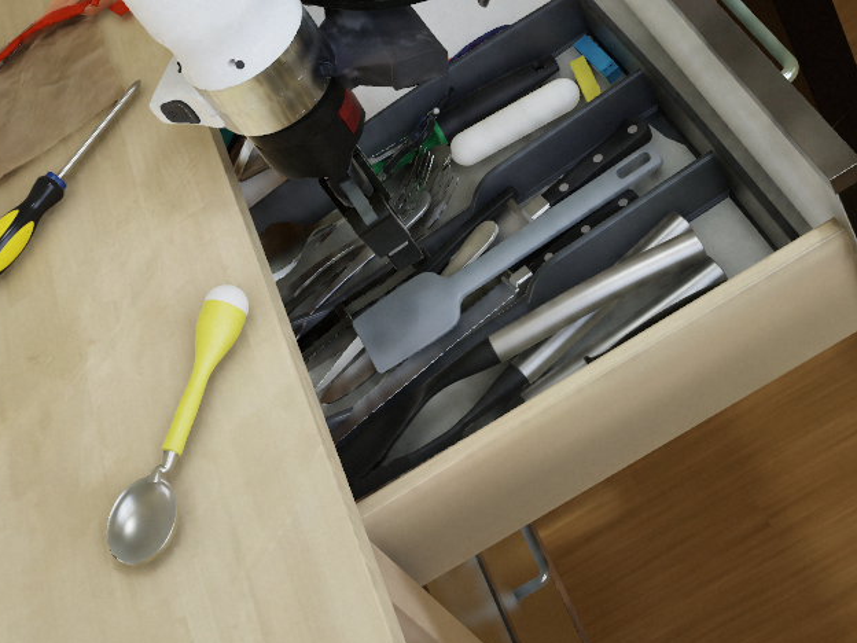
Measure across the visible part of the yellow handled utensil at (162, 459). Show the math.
Real size ~ 17.6 cm
Edge pixels: (128, 564), (221, 286)
Apparent size = sqrt((221 - 128)**2 + (564 - 286)**2) = 293 px
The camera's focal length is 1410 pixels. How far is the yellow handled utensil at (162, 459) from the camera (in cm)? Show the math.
Depth = focal length * real size / apparent size = 1410 * 17.6 / 293 = 84.7 cm
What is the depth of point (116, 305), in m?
0.966
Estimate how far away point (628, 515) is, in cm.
167.8
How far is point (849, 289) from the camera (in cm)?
86.8
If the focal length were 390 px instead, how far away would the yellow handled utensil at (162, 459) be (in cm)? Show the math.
Depth = focal length * real size / apparent size = 390 * 17.6 / 293 = 23.4 cm
